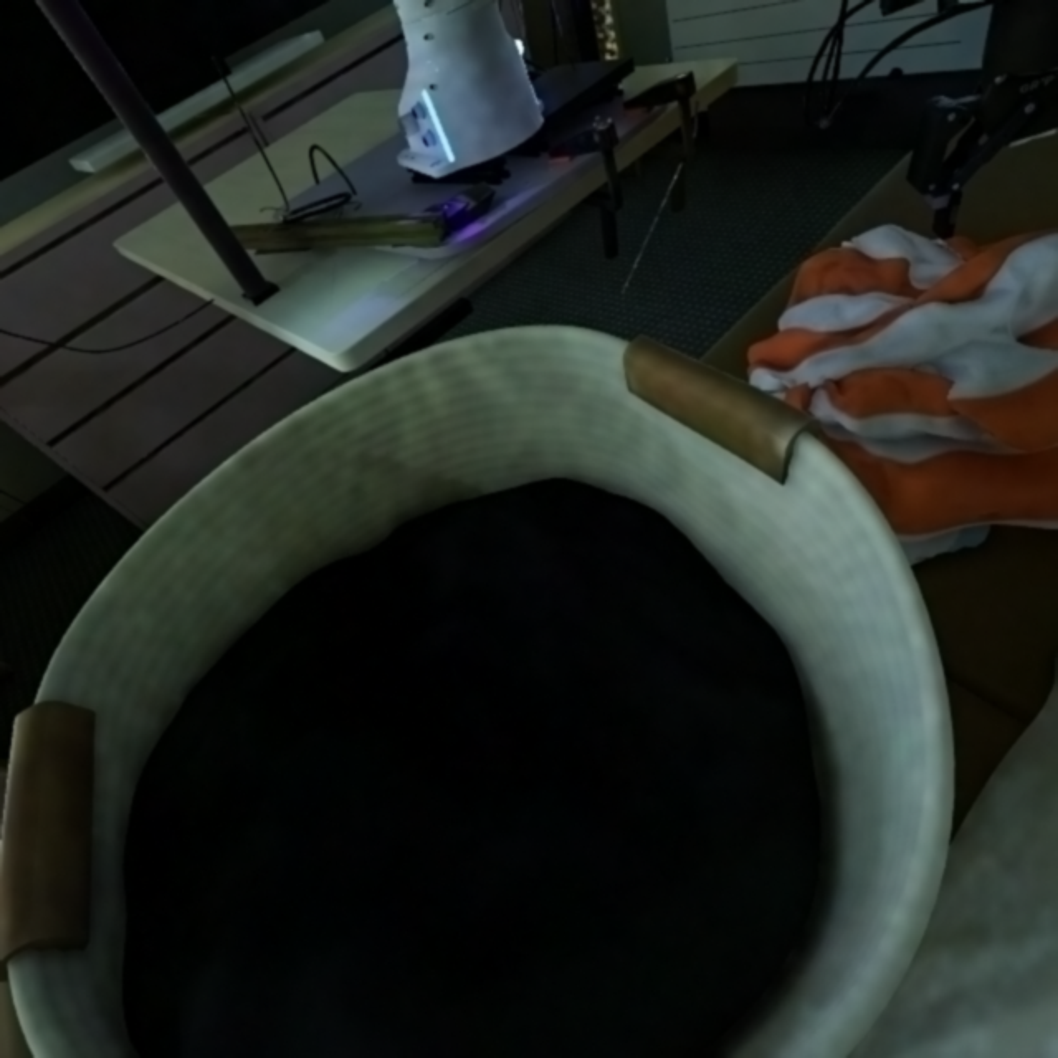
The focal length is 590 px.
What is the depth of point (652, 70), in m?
0.88
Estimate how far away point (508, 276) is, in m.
2.20
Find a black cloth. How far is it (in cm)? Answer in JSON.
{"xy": [422, 876], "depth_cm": 22.8}
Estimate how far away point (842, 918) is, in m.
0.23
